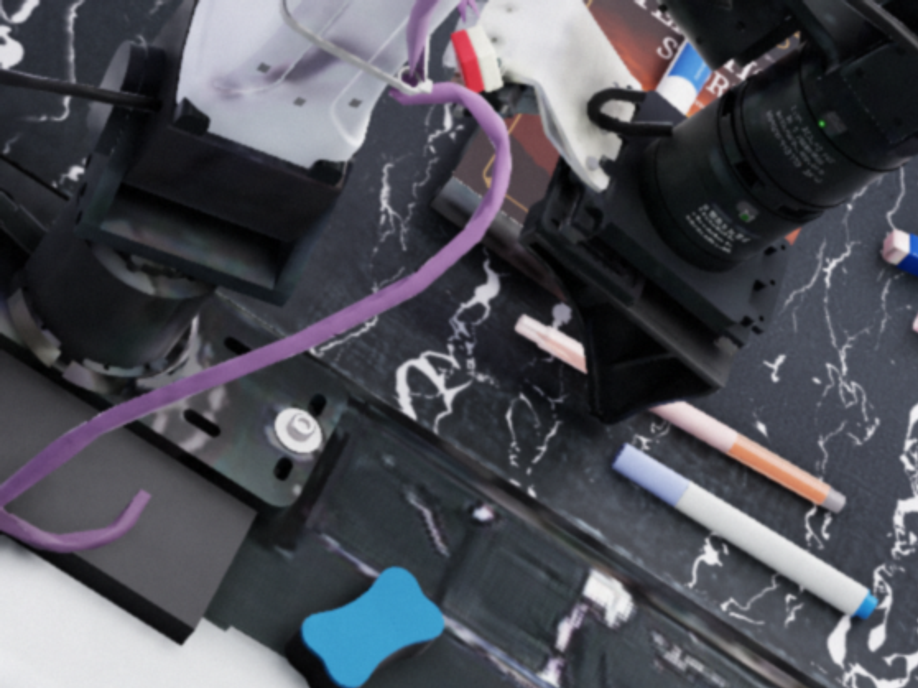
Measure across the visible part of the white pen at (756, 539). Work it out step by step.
True span ≈ 9.1 cm
Edge pixels: (683, 495), (872, 610)
Apparent span = √((872 - 683)² + (610 - 495)²) = 221 px
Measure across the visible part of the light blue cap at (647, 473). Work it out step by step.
True span ≈ 3.1 cm
Edge pixels: (615, 454), (682, 494)
Apparent span = √((682 - 615)² + (494 - 454)²) = 78 px
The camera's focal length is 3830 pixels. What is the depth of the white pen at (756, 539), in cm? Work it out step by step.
Depth = focal length · true span / apparent span = 3830 · 9.1 / 221 = 157.7 cm
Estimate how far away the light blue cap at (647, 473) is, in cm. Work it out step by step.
Depth = focal length · true span / apparent span = 3830 · 3.1 / 78 = 152.2 cm
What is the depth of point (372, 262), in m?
1.53
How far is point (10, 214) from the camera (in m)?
1.41
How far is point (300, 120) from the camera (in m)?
1.30
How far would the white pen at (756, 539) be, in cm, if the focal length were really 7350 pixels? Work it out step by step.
Depth = focal length · true span / apparent span = 7350 · 9.1 / 221 = 302.6 cm
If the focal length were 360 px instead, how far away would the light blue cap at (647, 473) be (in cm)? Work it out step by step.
Depth = focal length · true span / apparent span = 360 · 3.1 / 78 = 14.3 cm
